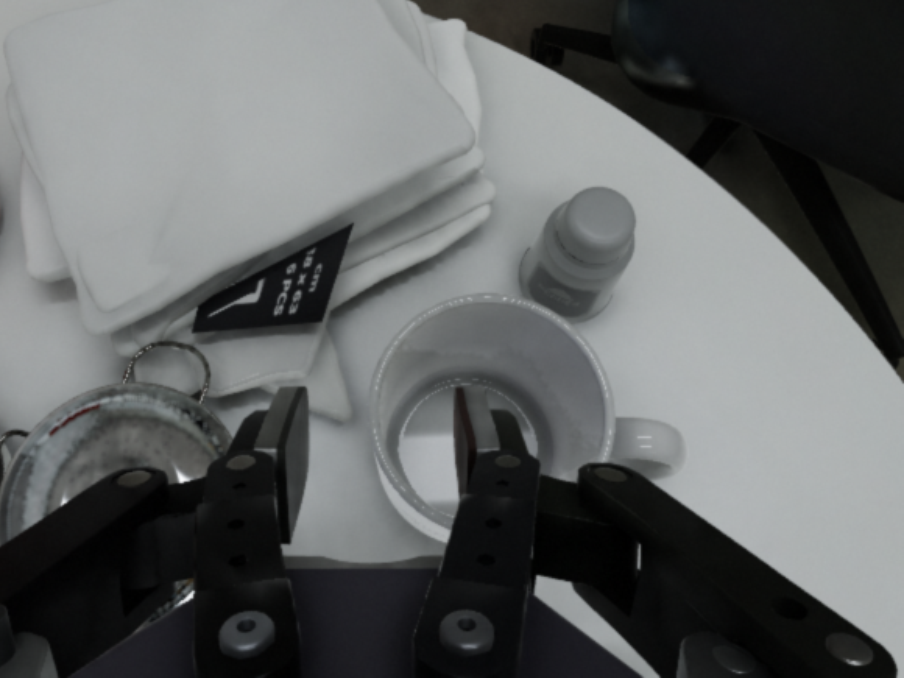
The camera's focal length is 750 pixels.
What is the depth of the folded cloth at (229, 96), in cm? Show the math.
Physical span ≈ 16.2 cm
Opposite edges: (43, 190), (387, 18)
Span in the image = √((387 − 43)² + (190 − 18)²) = 385 px
Distance from the camera = focal length × physical span / span in the image = 750 × 16.2 / 385 = 31.6 cm
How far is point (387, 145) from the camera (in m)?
0.302
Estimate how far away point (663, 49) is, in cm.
69.0
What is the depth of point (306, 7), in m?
0.327
